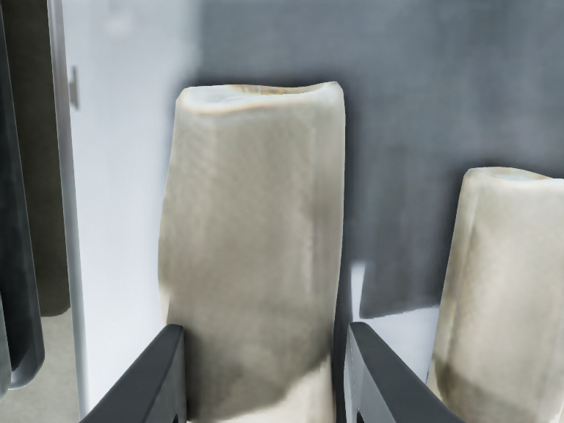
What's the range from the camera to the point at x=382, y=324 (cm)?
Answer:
12.8 cm
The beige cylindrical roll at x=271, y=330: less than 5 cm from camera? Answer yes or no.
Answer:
No
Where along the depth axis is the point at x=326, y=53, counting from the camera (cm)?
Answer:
11.3 cm
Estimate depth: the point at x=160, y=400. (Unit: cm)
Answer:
8.8 cm
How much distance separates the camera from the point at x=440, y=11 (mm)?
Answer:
112 mm
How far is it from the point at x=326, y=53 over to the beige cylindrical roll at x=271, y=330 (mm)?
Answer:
47 mm
